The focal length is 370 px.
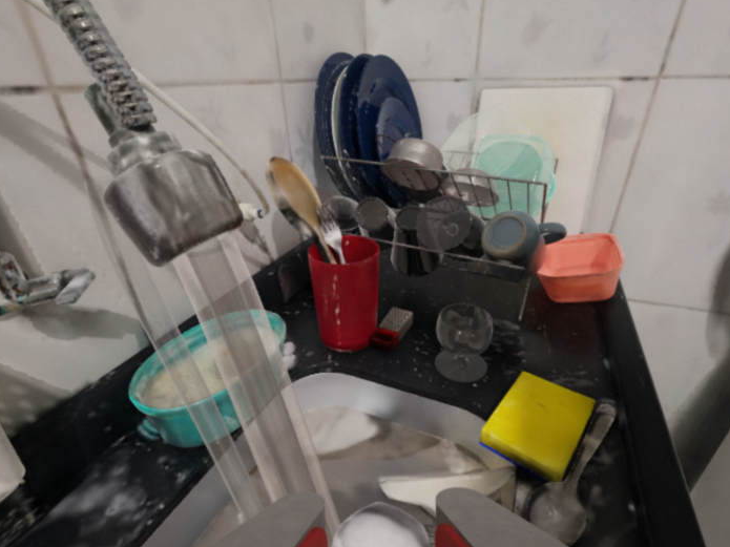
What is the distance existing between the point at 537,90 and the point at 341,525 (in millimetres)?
774

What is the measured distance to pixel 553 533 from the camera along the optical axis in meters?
0.279

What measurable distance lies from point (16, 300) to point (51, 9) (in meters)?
0.223

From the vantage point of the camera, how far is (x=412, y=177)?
59.3cm

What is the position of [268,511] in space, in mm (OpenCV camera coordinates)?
(-34, 84, 130)

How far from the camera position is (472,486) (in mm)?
338

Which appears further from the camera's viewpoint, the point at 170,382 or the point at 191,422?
the point at 170,382

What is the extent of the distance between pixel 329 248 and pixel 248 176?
158 millimetres

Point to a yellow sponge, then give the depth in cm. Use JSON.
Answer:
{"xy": [530, 433], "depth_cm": 34.2}

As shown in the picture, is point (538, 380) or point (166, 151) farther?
point (538, 380)

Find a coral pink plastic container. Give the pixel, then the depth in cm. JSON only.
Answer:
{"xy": [565, 278], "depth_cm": 52.9}

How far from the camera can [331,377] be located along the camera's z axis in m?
0.472

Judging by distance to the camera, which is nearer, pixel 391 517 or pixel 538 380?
pixel 391 517

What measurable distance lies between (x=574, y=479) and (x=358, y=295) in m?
0.277

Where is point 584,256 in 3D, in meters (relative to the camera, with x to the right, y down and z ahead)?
(0.392, -0.030, 0.647)

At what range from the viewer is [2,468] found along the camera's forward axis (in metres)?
0.246

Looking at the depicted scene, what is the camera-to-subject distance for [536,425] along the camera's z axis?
0.349m

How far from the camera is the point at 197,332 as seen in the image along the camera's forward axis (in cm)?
44.4

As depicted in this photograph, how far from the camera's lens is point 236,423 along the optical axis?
37.9cm
